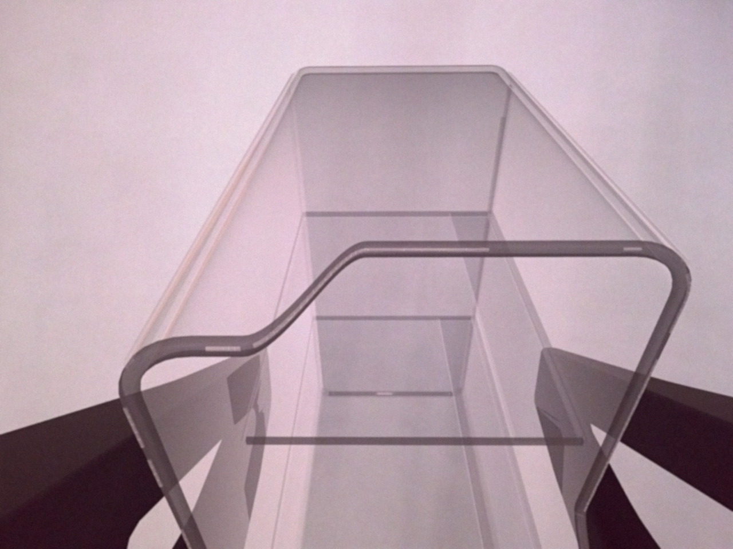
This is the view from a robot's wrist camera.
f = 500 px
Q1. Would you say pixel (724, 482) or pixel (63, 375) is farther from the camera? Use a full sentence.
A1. In terms of distance to the camera, between pixel (724, 482) and pixel (63, 375) the larger belongs to pixel (63, 375).

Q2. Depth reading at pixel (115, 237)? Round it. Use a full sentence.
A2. Pixel (115, 237) sits 22 centimeters from the camera.

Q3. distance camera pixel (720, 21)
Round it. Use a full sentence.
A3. As far as I can tell, pixel (720, 21) is 23 centimeters from the camera.

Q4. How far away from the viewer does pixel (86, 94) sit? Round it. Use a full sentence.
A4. Pixel (86, 94) lies at roughly 23 centimeters from the camera.

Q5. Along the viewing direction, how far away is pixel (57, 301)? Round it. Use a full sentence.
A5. Pixel (57, 301) is at a depth of 22 centimeters.

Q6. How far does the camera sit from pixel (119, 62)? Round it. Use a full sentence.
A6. Pixel (119, 62) is at a depth of 23 centimeters.

